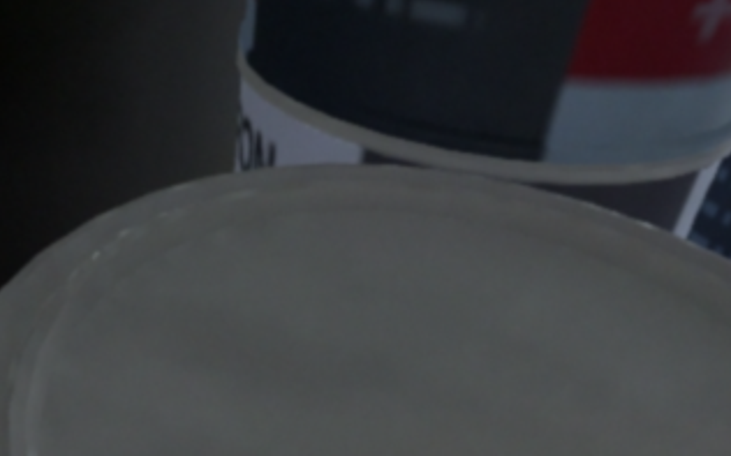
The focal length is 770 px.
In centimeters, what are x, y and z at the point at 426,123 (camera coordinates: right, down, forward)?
(0.9, -1.7, 13.0)

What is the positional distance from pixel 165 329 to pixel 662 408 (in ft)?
0.178

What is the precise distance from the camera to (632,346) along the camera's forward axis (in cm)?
9.8

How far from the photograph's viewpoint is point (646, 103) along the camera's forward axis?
13.0 centimetres

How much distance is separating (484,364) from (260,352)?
0.025 meters

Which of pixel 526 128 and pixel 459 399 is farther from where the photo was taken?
pixel 526 128

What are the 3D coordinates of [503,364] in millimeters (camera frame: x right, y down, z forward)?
(15, 15, 90)

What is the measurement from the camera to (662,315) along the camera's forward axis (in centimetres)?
10.5

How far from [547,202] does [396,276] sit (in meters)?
0.031

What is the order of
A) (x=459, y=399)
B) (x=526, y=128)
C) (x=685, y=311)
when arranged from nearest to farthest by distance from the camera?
(x=459, y=399), (x=685, y=311), (x=526, y=128)

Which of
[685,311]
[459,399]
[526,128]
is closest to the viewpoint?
[459,399]

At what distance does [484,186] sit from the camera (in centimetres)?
12.3

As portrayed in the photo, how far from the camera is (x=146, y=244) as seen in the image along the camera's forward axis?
9.5cm

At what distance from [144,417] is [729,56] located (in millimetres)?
108

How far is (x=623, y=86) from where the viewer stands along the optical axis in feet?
0.418

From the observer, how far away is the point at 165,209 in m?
0.105

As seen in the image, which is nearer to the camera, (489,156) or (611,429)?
(611,429)

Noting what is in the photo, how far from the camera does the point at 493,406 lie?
84mm

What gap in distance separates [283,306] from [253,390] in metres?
0.016

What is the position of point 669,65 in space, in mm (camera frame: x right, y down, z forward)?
(44, -24, 128)

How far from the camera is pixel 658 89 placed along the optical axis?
130 mm

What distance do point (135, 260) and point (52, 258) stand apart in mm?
10
